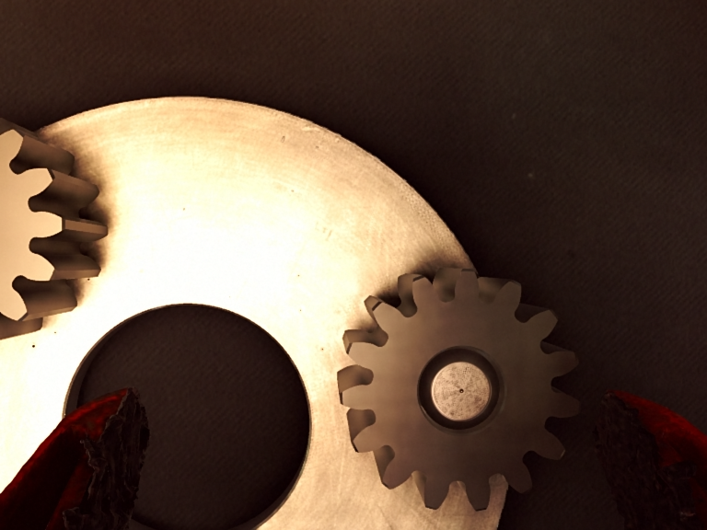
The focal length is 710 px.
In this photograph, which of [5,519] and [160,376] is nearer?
[5,519]

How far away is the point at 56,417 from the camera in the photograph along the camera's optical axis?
5.79 inches

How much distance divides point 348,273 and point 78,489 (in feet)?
0.271

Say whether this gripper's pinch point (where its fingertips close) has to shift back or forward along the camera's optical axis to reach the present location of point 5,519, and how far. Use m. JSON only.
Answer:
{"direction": "back", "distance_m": 0.029}

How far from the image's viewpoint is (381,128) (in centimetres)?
15.8

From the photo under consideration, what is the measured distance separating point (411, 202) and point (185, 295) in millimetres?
51

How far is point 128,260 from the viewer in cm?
14.8

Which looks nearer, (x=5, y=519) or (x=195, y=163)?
(x=5, y=519)

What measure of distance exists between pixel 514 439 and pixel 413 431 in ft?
0.058

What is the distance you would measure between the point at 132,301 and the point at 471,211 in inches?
2.97

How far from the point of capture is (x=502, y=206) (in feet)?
0.523

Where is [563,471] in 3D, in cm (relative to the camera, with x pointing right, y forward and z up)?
(4.7, 16.0, -4.6)

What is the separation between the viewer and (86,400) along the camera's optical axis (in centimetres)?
15.5

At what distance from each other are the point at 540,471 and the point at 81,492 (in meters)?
0.113

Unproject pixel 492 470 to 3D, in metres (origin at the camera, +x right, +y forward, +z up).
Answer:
(0.024, 0.124, -0.036)

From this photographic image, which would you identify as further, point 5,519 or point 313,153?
point 313,153

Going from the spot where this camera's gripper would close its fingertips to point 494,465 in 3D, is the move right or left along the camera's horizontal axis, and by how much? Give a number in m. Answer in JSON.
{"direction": "right", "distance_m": 0.021}

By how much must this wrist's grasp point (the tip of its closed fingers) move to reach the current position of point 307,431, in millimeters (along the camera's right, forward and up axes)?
(-14, 56, -13)

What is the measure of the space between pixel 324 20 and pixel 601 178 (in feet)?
0.233

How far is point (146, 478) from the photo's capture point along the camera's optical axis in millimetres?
156

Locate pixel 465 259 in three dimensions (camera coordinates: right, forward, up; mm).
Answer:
(24, 151, 1)

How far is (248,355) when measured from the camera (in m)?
0.157

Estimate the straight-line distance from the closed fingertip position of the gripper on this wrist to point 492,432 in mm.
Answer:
31

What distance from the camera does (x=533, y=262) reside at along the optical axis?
16.0 cm

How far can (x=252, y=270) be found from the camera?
14.9 cm
